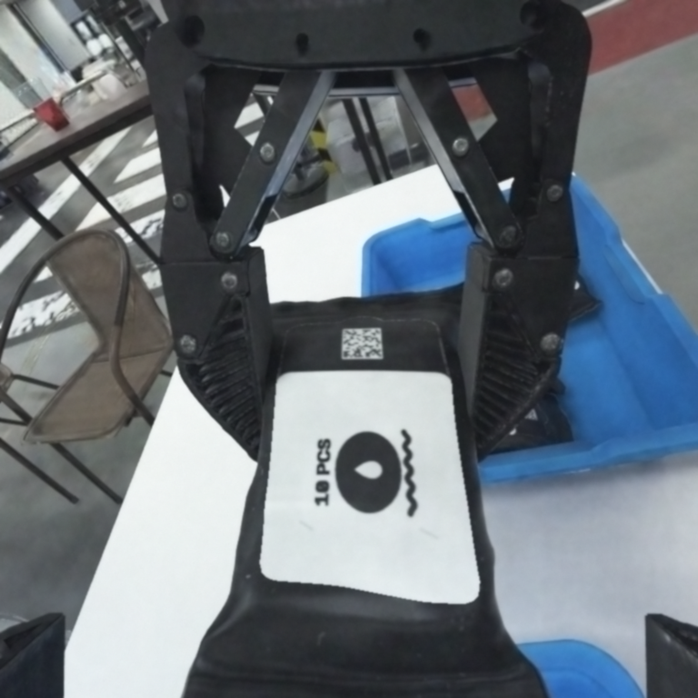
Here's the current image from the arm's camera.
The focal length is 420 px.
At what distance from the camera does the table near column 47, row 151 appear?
about 1.272 m
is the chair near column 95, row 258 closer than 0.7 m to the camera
no
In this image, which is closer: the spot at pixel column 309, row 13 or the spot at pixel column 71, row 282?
the spot at pixel column 309, row 13
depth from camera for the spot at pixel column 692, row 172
about 1.510 m
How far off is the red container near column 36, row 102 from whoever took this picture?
about 1.318 m
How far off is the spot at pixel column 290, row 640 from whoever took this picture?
about 0.109 m
